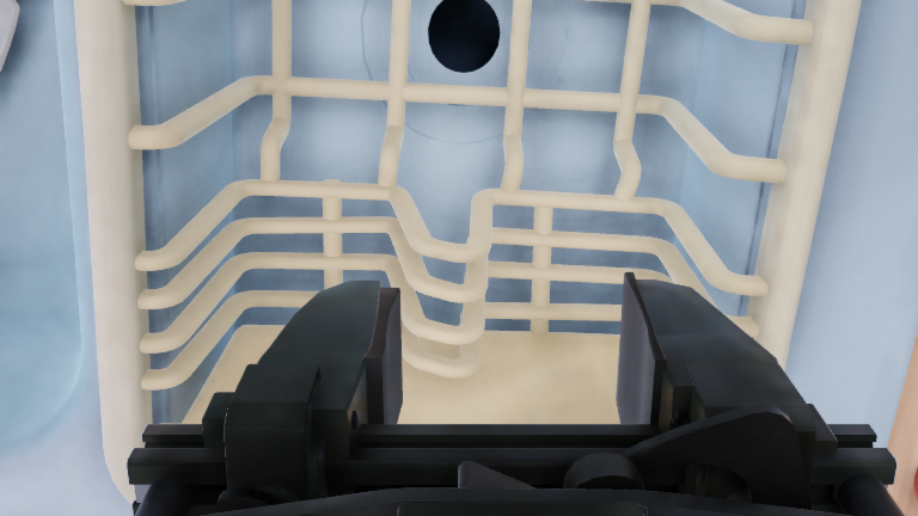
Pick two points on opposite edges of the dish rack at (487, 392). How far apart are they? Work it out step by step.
Real size ~ 12.9 cm
Edge pixels: (90, 252), (809, 252)
Size in pixels = 809 - 90 = 719 px
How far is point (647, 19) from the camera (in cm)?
21.5
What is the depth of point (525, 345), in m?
0.224
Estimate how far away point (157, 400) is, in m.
0.199
